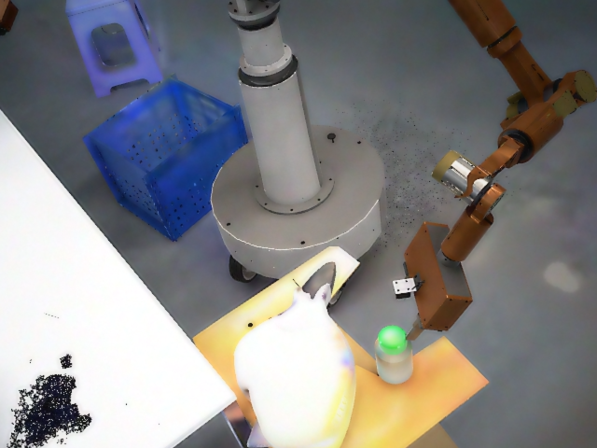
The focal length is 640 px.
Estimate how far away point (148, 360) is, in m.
1.223
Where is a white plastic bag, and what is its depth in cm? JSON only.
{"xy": [291, 398], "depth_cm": 109.7}
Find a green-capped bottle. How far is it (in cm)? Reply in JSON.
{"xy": [396, 370], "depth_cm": 118.4}
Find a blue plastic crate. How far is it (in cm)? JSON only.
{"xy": [171, 187], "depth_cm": 223.8}
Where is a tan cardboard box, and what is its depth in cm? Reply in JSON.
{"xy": [392, 436], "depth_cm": 116.7}
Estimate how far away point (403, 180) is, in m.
2.359
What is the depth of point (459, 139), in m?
2.435
